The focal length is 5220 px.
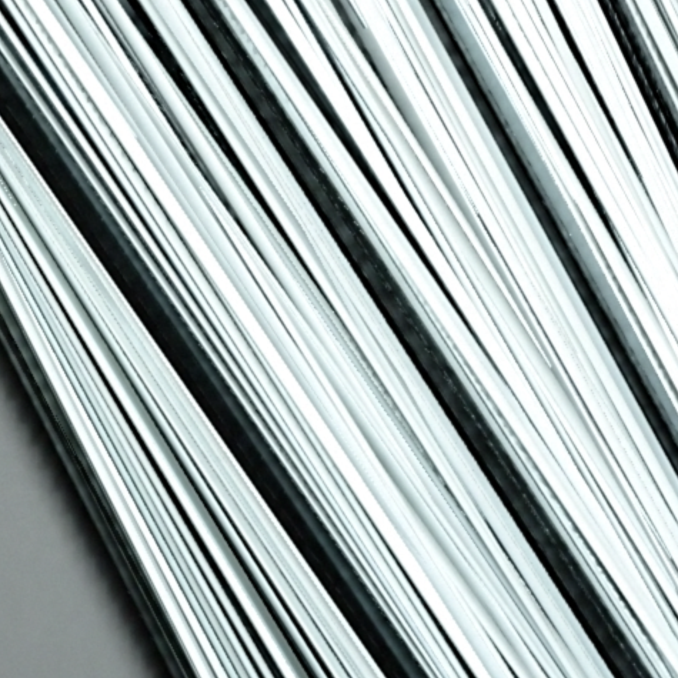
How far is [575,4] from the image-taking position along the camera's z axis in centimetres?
128.6

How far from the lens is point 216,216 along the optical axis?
121.5 centimetres

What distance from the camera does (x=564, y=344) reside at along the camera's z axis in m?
1.25

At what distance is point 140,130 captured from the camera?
120.9cm

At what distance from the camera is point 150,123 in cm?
121.0

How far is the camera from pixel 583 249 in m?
1.27

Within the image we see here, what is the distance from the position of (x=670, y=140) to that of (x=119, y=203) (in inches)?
6.61

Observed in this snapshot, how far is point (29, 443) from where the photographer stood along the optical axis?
119.1 centimetres

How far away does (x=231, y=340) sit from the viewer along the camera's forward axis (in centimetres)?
121.0

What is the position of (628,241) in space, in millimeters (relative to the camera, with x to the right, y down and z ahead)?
(71, -24, 1274)

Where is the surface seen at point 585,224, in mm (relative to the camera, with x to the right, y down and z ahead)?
(60, -28, 1273)

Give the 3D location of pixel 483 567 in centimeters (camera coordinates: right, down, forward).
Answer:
(3.4, 5.4, 122.8)

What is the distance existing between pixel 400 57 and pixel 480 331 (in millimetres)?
69

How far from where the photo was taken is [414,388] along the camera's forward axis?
1233 mm
